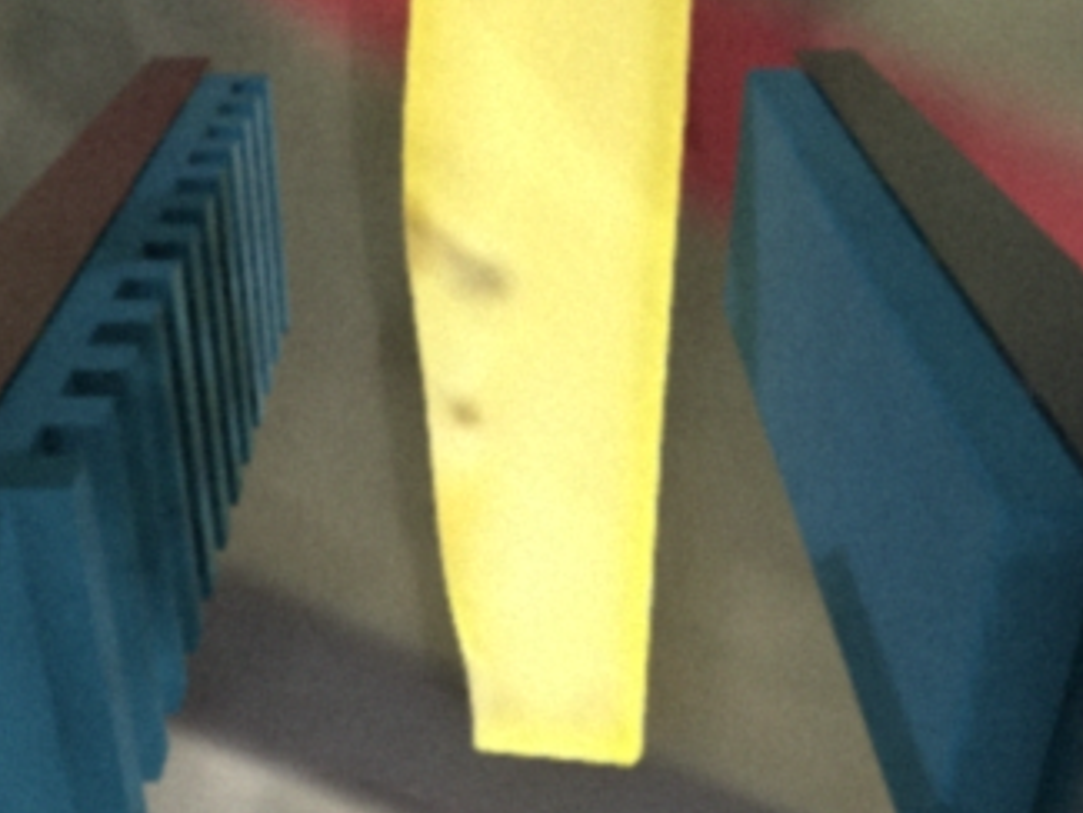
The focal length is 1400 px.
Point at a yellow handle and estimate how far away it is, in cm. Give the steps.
Position in the image: (581, 154)
Endpoints: (403, 216), (675, 216)
Span in the image = 675 - 403 = 272 px
True span ≈ 1.8 cm
Distance from the camera = focal length × true span / span in the image = 1400 × 1.8 / 272 = 9.3 cm
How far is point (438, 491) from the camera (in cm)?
10.1
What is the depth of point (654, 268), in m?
0.094
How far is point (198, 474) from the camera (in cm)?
6.2
